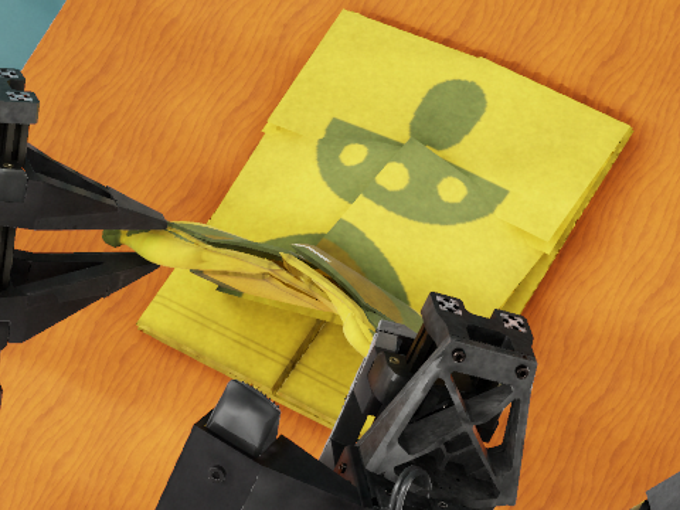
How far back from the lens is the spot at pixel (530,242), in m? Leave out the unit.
1.32
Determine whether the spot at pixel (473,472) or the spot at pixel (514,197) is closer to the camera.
spot at pixel (473,472)
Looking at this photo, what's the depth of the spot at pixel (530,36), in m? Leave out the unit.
1.40
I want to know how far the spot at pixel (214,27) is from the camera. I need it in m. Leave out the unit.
1.43
